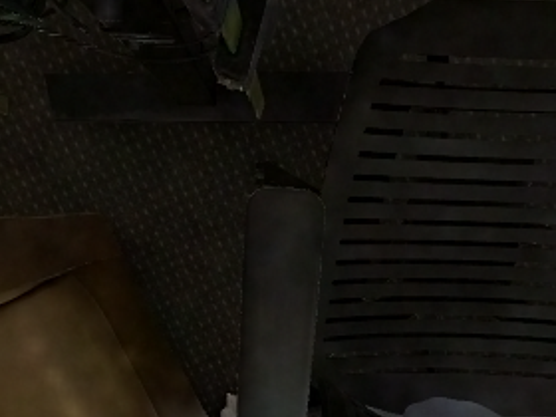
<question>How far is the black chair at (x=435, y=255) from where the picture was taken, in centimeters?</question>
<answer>The depth is 53.5cm.</answer>
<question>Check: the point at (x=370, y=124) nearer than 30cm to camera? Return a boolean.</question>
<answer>False</answer>
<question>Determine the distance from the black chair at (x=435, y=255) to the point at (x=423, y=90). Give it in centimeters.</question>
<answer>Looks like 19.8cm.</answer>
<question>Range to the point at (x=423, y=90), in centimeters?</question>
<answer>The point at (x=423, y=90) sits about 49.7cm away.</answer>
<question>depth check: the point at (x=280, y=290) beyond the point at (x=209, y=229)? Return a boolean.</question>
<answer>False</answer>
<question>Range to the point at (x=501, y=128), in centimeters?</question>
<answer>The camera is 51.2cm from the point at (x=501, y=128).</answer>
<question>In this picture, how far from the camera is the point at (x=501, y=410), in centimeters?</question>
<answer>Depth: 53.6cm.</answer>
